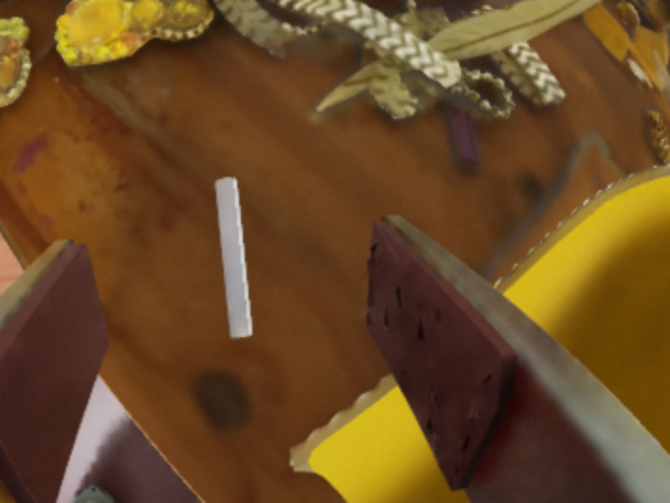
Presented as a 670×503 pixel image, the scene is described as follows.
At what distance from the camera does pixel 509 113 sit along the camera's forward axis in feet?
0.562

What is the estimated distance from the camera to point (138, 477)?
1.854 ft

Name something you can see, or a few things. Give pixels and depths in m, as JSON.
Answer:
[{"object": "pale curved strip", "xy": [548, 14], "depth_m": 0.165}]

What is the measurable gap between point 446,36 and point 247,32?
0.081m

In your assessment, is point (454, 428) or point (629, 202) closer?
point (454, 428)

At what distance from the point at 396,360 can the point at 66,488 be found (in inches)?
29.29

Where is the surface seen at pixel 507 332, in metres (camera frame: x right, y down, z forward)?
(0.018, 0.008, 0.043)

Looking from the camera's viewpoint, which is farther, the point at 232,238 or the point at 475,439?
the point at 232,238

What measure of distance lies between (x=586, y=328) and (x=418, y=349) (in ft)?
0.465

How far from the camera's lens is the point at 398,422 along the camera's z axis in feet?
0.353

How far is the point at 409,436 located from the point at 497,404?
0.082 m

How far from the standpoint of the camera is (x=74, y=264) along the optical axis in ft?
0.193

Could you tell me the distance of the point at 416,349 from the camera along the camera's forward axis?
6.0cm

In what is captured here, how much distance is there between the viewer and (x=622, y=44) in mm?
202

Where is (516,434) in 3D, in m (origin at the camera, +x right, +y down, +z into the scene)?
(0.020, 0.018, 0.039)

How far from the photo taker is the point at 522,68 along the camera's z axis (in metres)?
0.178

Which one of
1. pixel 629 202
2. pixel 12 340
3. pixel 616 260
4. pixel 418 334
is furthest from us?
pixel 616 260

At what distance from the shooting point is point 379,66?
0.525 feet
